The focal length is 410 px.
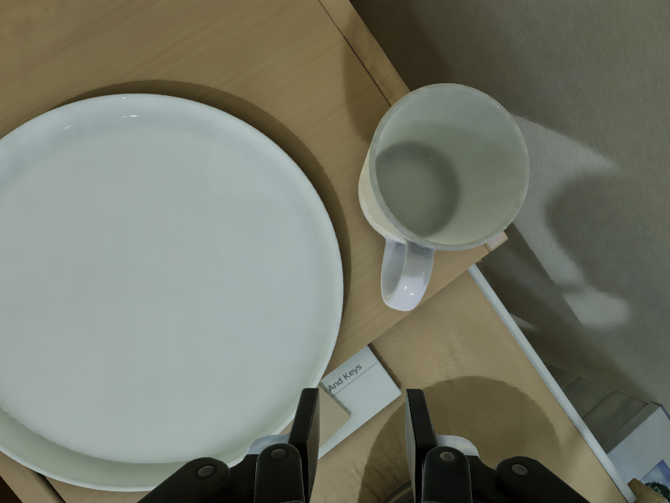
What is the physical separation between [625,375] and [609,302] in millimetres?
138

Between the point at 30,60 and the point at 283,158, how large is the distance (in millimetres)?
187

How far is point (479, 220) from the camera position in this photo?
253 millimetres

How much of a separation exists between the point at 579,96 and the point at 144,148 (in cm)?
32.4

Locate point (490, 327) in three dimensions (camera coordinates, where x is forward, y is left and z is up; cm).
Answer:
(35.8, -14.0, -6.8)

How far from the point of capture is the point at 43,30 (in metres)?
0.297

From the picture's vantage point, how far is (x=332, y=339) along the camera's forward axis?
28.9 cm

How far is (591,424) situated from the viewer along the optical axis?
1.675ft

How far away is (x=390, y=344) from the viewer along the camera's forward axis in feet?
1.148

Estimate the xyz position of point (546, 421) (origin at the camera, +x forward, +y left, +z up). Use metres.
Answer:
(0.361, -0.194, -0.155)

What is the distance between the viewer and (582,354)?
56.6 cm

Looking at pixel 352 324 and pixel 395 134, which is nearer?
pixel 395 134

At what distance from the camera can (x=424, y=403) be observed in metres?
0.143

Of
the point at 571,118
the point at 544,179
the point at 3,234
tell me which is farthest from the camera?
the point at 544,179

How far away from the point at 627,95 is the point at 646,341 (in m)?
0.284

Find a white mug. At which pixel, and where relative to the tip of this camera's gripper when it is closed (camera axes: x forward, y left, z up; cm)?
[450,173], offset (14.6, -7.8, 12.3)

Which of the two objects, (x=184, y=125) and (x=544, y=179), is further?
(x=544, y=179)

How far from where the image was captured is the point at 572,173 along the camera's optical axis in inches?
14.11
